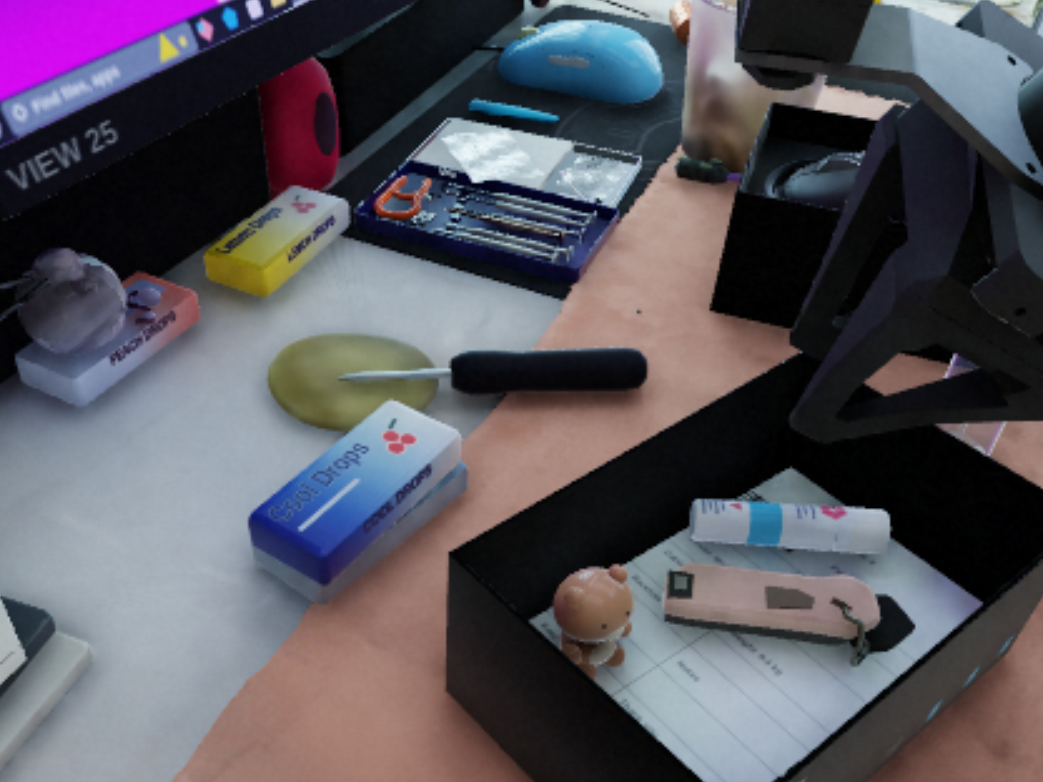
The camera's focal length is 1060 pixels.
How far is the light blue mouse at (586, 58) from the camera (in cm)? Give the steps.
Physical size ≈ 10.7 cm
Edge pixels: (511, 43), (661, 74)
Size in the image = sqrt((661 - 511)^2 + (74 - 43)^2) = 153 px
Distance from the camera = focal length * physical size / size in the image = 1060 * 10.7 / 153 = 74.1 cm
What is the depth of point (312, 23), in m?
0.428
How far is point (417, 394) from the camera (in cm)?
48.1
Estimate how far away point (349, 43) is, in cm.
62.2
